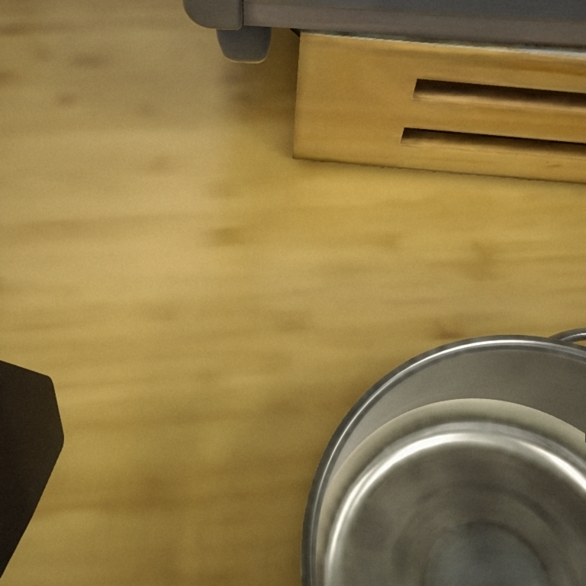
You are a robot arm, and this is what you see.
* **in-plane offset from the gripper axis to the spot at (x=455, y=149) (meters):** 0.06 to the right and 0.02 down
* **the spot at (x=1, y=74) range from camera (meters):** 0.31
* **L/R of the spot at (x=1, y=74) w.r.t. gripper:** left
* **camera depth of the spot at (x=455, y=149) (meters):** 0.28
